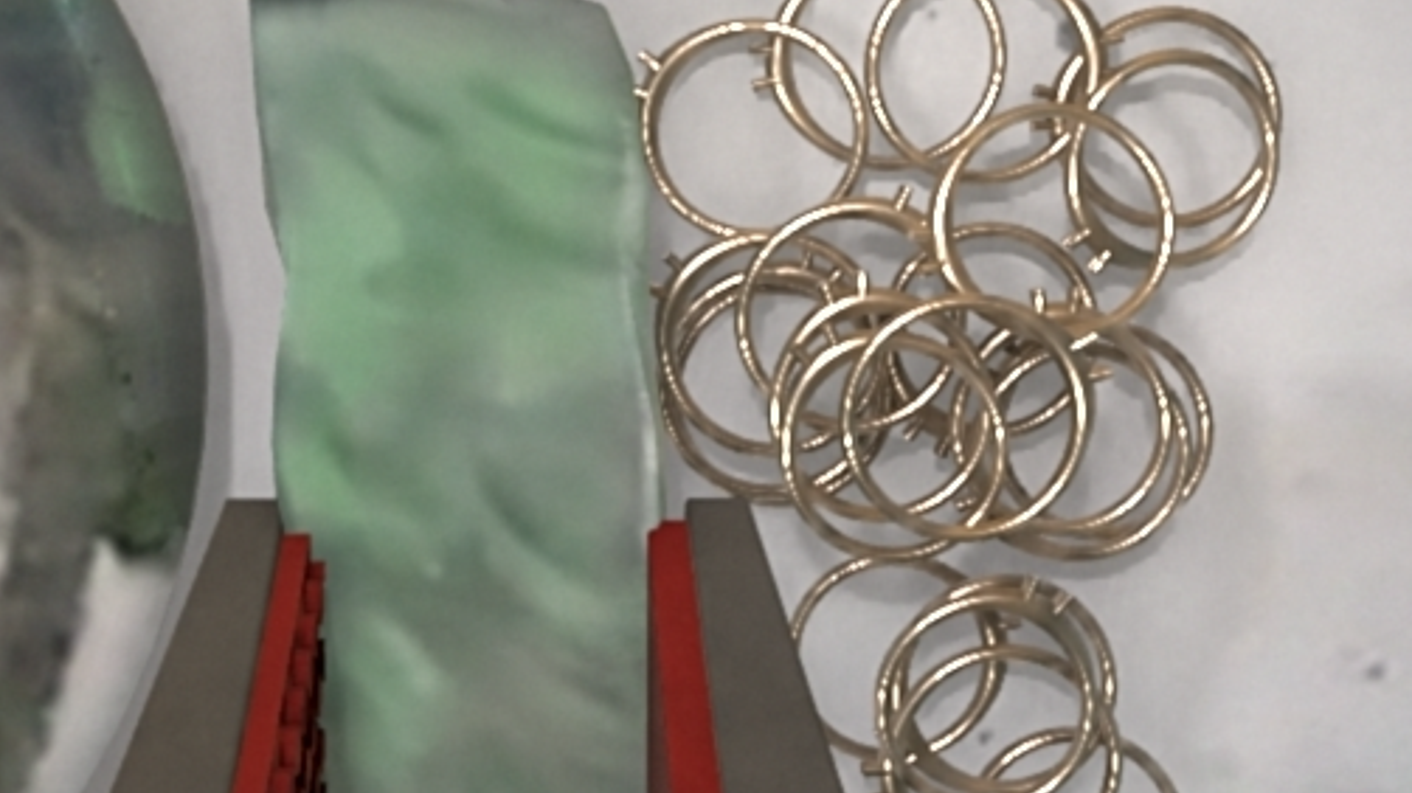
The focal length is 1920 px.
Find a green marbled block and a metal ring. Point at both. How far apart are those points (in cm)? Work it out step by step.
Green marbled block: at (437, 229), depth ≈ 14.0 cm
Metal ring: at (794, 400), depth ≈ 15.0 cm
Gap in the image plane ≈ 3.1 cm
Depth gap = 15.0 - 14.0 = 1.0 cm
Total distance = sqrt(gap in the image plane^2 + depth gap^2) = sqrt(3.1^2 + 1.0^2) = 3.3 cm
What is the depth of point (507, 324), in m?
0.139
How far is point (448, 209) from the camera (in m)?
0.140
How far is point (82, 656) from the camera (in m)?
0.149
